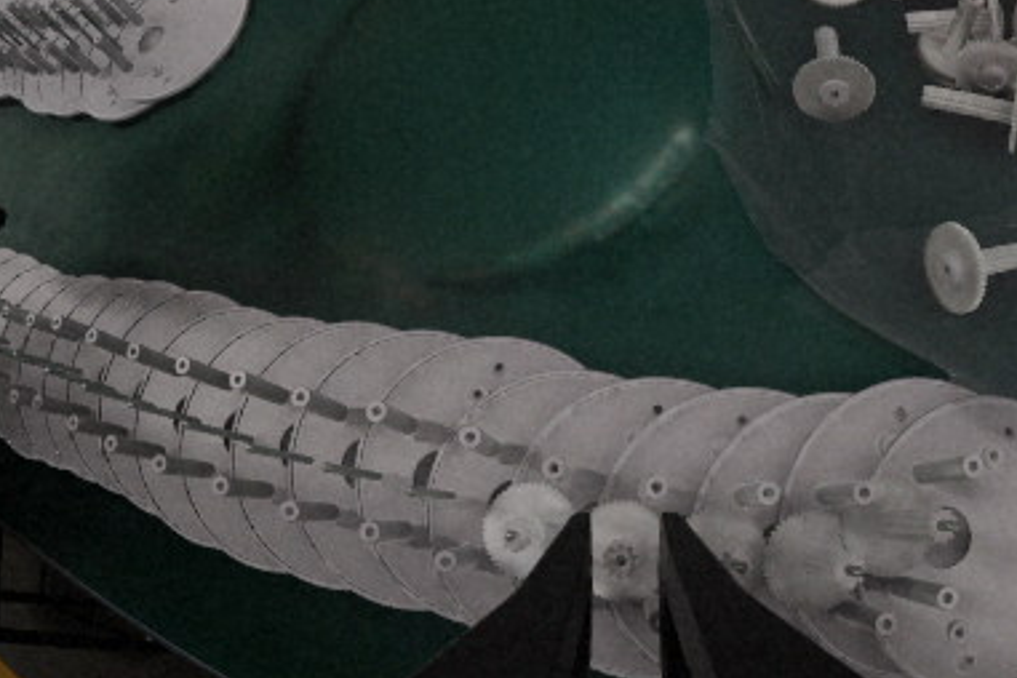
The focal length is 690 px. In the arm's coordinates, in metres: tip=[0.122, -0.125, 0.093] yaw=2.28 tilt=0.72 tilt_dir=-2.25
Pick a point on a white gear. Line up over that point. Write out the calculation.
White gear: at (839, 92)
Where the gripper would land: (636, 538)
Offset right in the image ~ 0.051 m
Offset up in the image ~ 0.105 m
Image right, in the arm's axes = (cos(yaw), sin(yaw)) = (cos(2.28), sin(2.28)) = (-0.651, 0.759)
Image up, in the arm's axes = (-sin(yaw), cos(yaw)) = (-0.759, -0.651)
Move = offset right * image right + offset up * image up = 0.051 * (-0.651, 0.759) + 0.105 * (-0.759, -0.651) = (-0.113, -0.030) m
Target = tip + move = (0.122, -0.125) + (-0.113, -0.030) = (0.009, -0.155) m
Distance to move = sqrt((-0.113)**2 + (-0.030)**2) = 0.117 m
Lined up to begin with (within 0.02 m)? 0.117 >= 0.02, so no
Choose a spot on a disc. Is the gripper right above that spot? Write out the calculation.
Disc: at (519, 404)
Where the gripper would land: (636, 538)
Offset right in the image ~ -0.027 m
Offset up in the image ~ 0.030 m
Image right, in the arm's axes = (cos(yaw), sin(yaw)) = (cos(2.28), sin(2.28)) = (-0.651, 0.759)
Image up, in the arm's axes = (-sin(yaw), cos(yaw)) = (-0.759, -0.651)
Move = offset right * image right + offset up * image up = -0.027 * (-0.651, 0.759) + 0.030 * (-0.759, -0.651) = (-0.005, -0.040) m
Target = tip + move = (0.122, -0.125) + (-0.005, -0.040) = (0.117, -0.165) m
Distance to move = sqrt((-0.005)**2 + (-0.040)**2) = 0.040 m
Lined up (within 0.02 m)? 0.040 >= 0.02, so no
